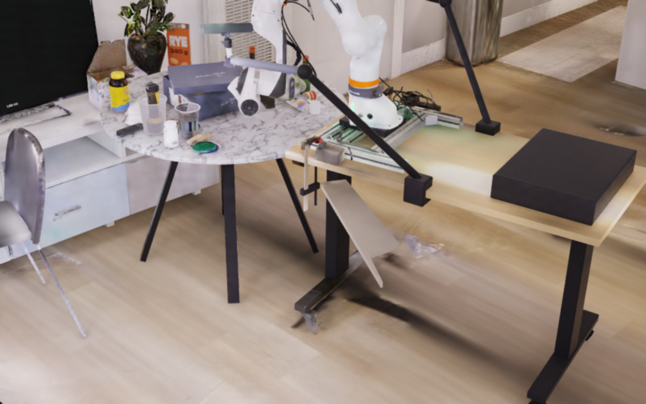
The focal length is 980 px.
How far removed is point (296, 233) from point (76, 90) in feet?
4.028

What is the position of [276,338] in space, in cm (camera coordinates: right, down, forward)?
(-19.1, 55.3, 396.8)

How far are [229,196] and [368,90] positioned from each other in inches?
31.49

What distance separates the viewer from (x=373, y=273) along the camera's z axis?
329.6 cm

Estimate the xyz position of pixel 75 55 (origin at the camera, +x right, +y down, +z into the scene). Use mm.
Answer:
(-1126, -667, 4439)

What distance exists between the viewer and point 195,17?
519.8 cm

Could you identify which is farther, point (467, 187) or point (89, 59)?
point (89, 59)

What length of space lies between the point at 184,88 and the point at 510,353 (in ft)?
5.531

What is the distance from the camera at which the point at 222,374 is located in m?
3.758

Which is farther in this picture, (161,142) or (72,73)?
(72,73)

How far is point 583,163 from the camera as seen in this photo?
11.177 ft

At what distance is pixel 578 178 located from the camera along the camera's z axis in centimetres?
330.3

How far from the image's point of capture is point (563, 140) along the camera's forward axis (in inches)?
140.79

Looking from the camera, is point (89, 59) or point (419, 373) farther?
point (89, 59)

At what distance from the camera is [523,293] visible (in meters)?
4.281

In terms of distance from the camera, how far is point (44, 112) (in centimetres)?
442.9

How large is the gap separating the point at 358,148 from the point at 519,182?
25.07 inches

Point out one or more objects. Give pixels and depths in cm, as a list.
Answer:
- dark grey chair (24, 155): 379.3 cm
- potted plant (139, 48): 455.3 cm
- flat black box (559, 170): 335.5 cm
